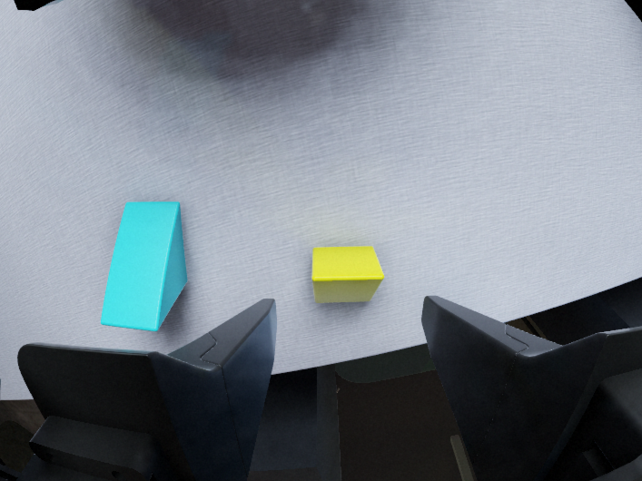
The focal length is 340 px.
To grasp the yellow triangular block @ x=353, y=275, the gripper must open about 2.7 cm.
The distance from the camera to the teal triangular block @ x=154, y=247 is 13.3 cm.
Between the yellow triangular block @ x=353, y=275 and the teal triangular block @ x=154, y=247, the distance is 8.3 cm.
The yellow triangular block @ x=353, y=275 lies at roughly 12.5 cm from the camera.
